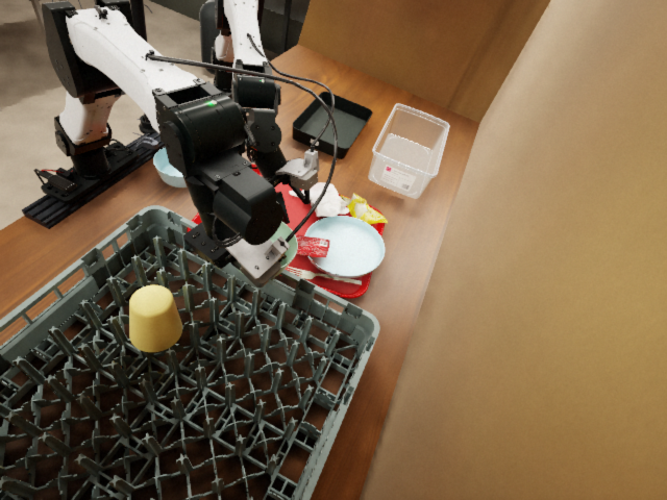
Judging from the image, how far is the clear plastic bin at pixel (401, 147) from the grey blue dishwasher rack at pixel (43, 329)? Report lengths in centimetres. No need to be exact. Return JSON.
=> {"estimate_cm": 102}
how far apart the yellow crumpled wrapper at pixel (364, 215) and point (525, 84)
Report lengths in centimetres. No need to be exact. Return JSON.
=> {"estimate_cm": 48}
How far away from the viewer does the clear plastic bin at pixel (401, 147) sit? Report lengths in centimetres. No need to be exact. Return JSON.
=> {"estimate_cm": 120}
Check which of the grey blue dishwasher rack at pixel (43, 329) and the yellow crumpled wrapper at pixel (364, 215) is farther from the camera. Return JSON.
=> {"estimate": "yellow crumpled wrapper"}
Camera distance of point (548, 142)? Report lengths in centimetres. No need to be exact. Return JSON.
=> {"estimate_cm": 49}
